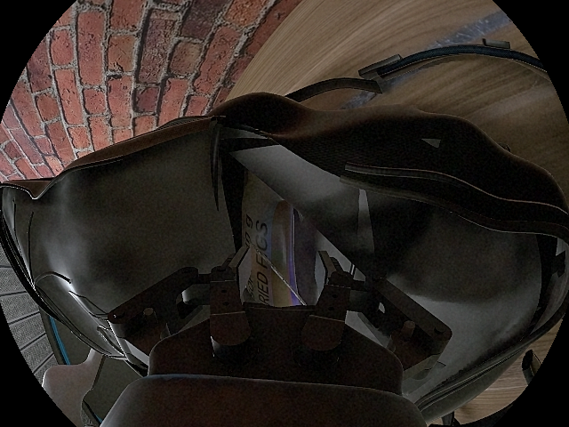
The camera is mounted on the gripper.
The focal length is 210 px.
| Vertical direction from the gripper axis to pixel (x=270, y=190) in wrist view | up |
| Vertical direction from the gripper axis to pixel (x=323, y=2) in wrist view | up |
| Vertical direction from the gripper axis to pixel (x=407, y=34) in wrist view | up |
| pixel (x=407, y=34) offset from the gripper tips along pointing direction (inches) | 1.3 |
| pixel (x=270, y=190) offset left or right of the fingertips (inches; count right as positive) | -0.6 |
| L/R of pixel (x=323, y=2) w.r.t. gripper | right |
